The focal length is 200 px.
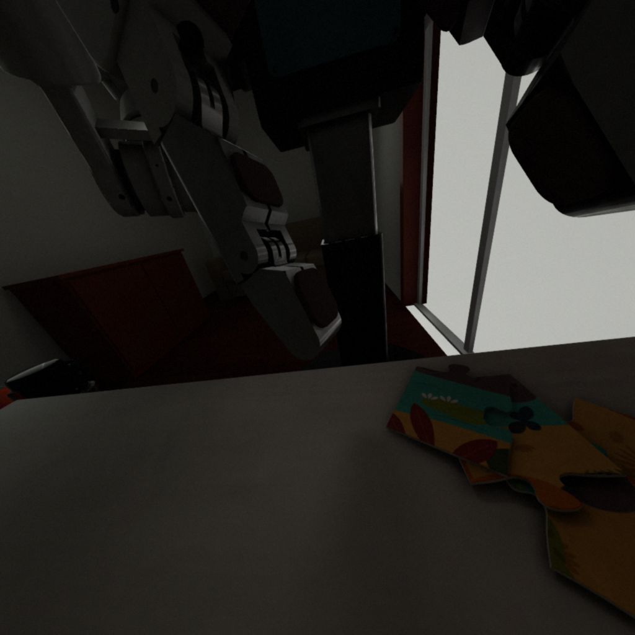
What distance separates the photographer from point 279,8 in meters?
0.31

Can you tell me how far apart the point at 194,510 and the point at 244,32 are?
0.59 m

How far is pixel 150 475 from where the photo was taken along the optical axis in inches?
4.75

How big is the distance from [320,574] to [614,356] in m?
0.22

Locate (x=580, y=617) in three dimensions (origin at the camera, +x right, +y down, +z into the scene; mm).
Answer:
(77, 88, 59)

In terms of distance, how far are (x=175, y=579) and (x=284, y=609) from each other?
47 millimetres

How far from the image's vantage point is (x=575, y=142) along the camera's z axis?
0.165ft

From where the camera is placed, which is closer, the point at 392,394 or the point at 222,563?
the point at 222,563

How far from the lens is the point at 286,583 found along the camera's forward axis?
0.07 metres

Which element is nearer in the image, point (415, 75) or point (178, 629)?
point (178, 629)

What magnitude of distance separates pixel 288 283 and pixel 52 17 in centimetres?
32.1

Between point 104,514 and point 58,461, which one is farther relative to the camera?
point 58,461

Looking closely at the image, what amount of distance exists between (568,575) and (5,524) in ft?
0.84

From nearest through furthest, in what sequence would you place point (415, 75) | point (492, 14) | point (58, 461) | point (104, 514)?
point (492, 14)
point (104, 514)
point (58, 461)
point (415, 75)

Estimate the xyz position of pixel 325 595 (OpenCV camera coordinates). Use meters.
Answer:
(0.003, 0.097, 0.071)

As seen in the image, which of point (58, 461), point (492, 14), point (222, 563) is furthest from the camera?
point (58, 461)

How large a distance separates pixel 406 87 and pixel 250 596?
1.912 ft

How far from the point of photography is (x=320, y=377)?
0.17 meters

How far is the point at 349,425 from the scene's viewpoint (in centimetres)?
12.6

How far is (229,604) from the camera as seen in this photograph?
2.87 inches

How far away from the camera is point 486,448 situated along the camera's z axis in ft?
0.31

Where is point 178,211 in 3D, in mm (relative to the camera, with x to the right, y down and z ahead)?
(-206, -157, 301)

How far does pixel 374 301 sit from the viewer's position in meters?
0.52
